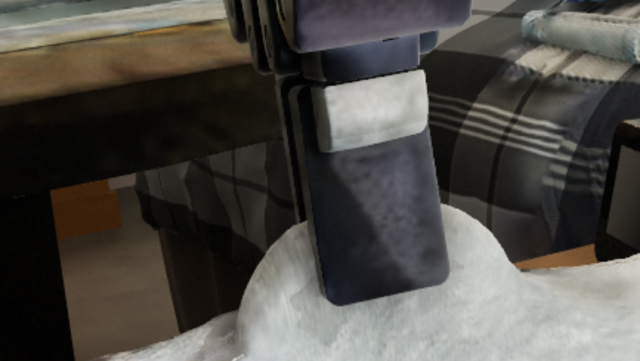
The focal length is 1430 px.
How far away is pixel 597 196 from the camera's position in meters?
1.12

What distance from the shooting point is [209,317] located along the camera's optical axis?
216.2cm

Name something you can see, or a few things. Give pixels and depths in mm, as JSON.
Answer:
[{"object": "pale roll", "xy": [611, 39], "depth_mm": 1181}]

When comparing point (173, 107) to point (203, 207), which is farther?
point (203, 207)

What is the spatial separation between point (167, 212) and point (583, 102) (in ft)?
3.35

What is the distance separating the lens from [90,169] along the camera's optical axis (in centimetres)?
89.9

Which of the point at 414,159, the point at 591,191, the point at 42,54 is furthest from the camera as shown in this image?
the point at 591,191

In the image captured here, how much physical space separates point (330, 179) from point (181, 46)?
2.245 ft

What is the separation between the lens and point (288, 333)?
24.2 cm

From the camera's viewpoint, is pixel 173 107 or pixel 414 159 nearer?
pixel 414 159

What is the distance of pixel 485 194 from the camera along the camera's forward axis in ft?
4.09

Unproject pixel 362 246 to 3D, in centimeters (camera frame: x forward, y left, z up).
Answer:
(23.6, -0.7, -1.1)

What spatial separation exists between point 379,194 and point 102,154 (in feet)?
2.23

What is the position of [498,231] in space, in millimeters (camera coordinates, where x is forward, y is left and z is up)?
(1230, -154, -44)

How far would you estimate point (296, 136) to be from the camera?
237 mm

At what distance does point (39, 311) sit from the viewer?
905 millimetres

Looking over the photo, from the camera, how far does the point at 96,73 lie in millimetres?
885

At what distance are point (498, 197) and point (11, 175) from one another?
0.49 m
